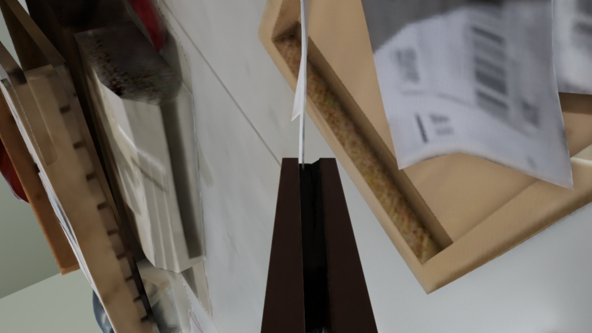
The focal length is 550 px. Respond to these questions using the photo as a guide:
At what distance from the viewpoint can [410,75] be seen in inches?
8.06

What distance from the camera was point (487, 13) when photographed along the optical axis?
0.161 m

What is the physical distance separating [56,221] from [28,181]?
5.5 centimetres

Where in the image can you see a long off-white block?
(158, 216)

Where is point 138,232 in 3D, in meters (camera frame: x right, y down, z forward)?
(-0.216, 0.091, 0.749)

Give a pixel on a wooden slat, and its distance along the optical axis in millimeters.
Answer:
(57, 241), 634 millimeters

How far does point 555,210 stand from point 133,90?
0.448m

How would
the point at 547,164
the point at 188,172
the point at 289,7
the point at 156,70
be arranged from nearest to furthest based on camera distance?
the point at 547,164
the point at 289,7
the point at 156,70
the point at 188,172

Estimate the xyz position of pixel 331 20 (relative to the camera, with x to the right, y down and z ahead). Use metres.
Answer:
(0.018, -0.075, 0.285)

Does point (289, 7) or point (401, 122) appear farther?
point (289, 7)

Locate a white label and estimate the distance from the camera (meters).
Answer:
(467, 60), 0.178 meters

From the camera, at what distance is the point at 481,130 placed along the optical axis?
7.56 inches

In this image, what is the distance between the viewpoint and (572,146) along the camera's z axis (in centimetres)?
19.2

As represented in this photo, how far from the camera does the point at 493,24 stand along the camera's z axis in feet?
0.530

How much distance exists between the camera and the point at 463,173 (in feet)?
0.797

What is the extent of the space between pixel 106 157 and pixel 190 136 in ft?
0.609

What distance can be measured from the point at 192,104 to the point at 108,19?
168 millimetres

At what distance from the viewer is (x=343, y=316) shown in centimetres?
10.7

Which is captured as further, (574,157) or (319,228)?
(574,157)

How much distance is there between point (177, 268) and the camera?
2.439ft
